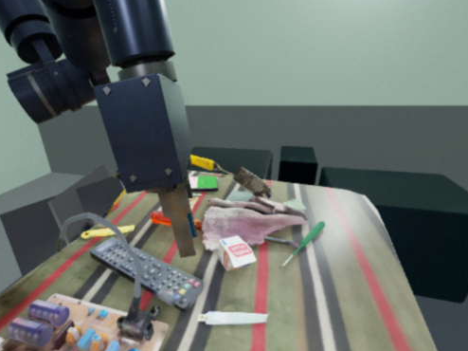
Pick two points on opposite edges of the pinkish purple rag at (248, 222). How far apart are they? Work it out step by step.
Actual size ≈ 18.6 cm
Edges: (201, 224), (306, 220)
Apparent size = √((306 − 201)² + (224 − 220)²) = 105 px
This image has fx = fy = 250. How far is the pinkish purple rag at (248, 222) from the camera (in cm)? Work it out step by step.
Depth = focal length × actual size ÷ apparent size = 250 × 18.6 ÷ 105 = 44.3 cm
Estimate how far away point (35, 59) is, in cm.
43.0
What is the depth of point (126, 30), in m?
0.193
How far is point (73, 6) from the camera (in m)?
0.251
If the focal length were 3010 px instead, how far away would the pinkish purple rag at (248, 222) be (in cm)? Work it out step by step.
Depth = focal length × actual size ÷ apparent size = 3010 × 18.6 ÷ 105 = 533.2 cm
